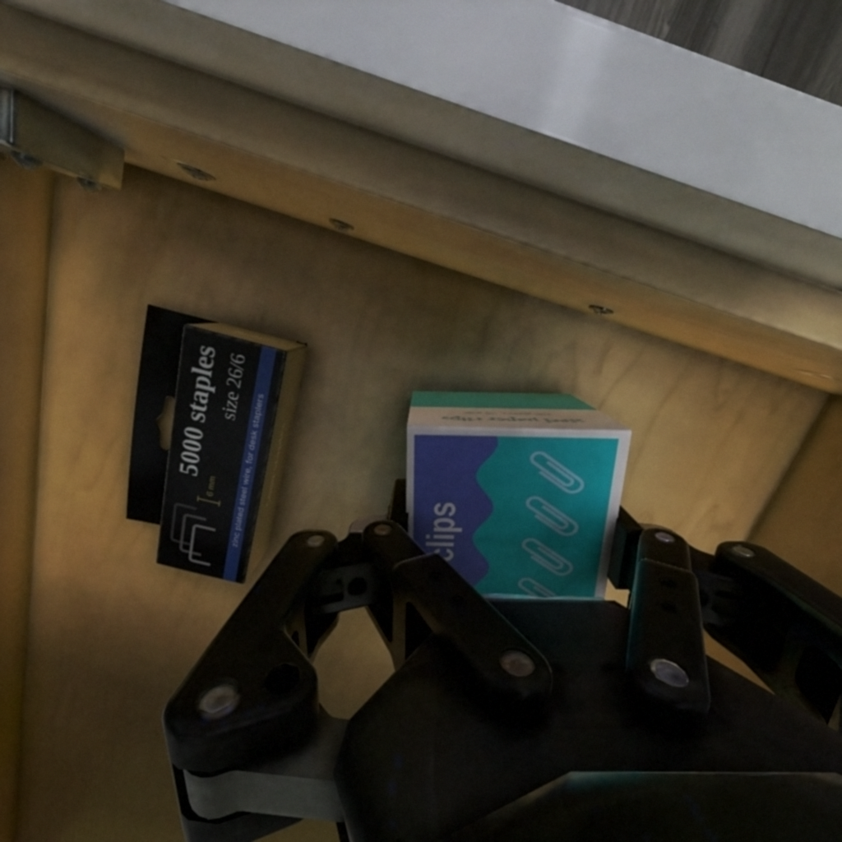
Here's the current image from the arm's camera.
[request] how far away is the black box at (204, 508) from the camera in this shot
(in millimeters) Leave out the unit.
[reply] 171
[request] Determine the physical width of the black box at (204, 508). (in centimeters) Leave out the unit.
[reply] 7.6
